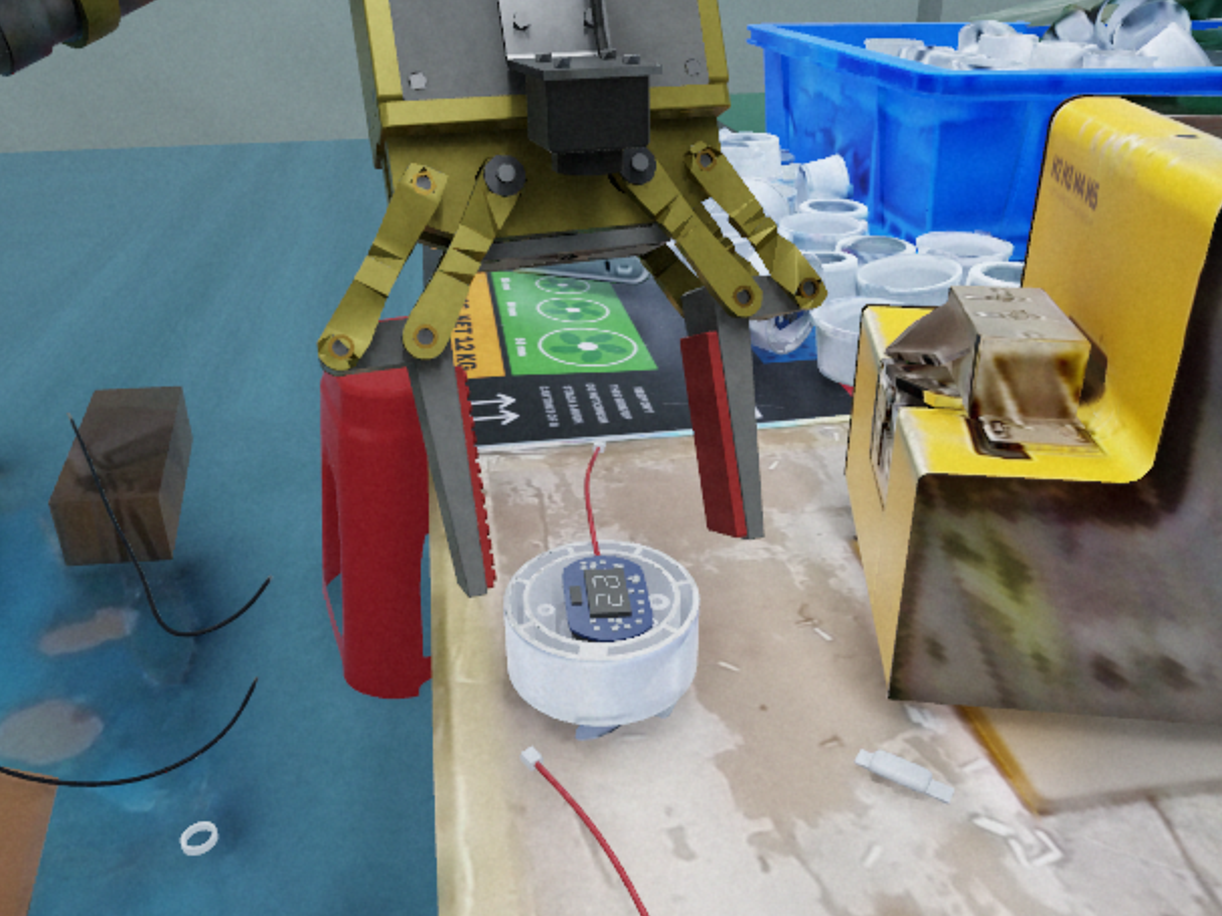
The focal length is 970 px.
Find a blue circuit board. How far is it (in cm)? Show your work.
Pixel: (625, 611)
Endpoints: (565, 603), (648, 593)
Span in the image = √((648 − 565)² + (603 − 593)²) = 84 px
Actual span ≈ 2.3 cm
Depth = focal length × actual span ÷ span in the image = 970 × 2.3 ÷ 84 = 26.6 cm
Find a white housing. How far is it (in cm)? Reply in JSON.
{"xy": [564, 667], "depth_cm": 24.3}
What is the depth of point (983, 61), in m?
0.751
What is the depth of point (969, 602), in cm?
24.4
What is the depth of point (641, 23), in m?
0.248
